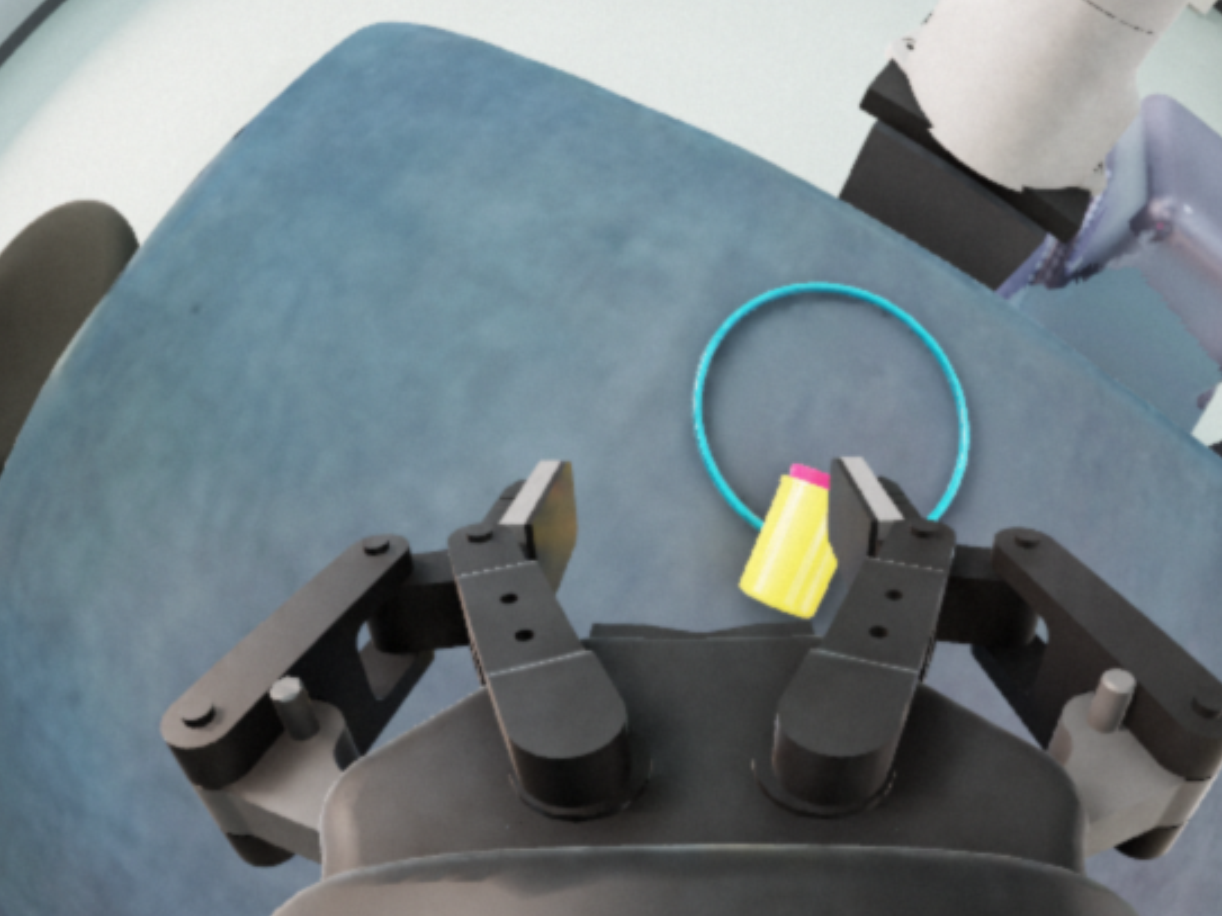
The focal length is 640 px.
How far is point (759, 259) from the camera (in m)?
0.34
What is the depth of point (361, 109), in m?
0.35
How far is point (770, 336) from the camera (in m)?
0.32
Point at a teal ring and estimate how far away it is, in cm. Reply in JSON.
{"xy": [899, 313], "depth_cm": 33.2}
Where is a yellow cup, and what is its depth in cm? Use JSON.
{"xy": [786, 545], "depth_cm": 25.0}
